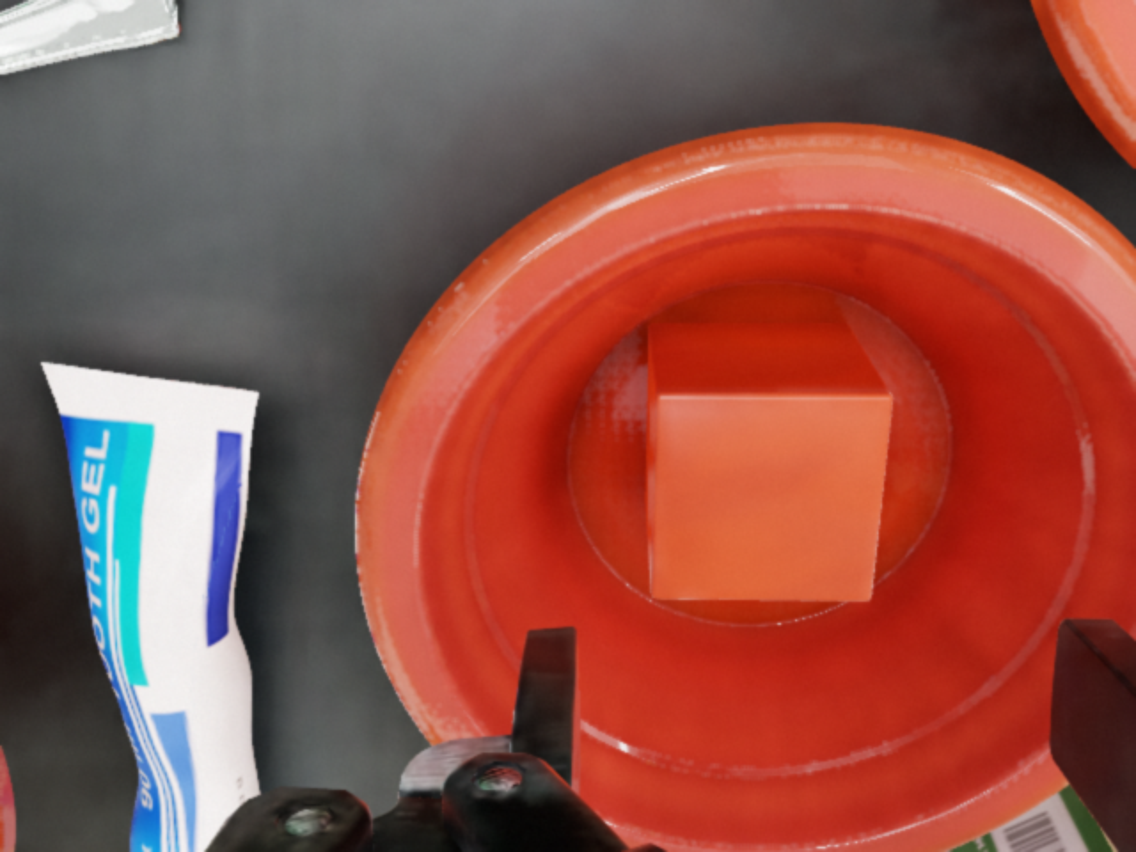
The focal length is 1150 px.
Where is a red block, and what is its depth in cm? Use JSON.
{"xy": [723, 400], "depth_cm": 22.3}
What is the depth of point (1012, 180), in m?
0.202
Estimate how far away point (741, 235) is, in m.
0.223
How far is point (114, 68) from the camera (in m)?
0.249
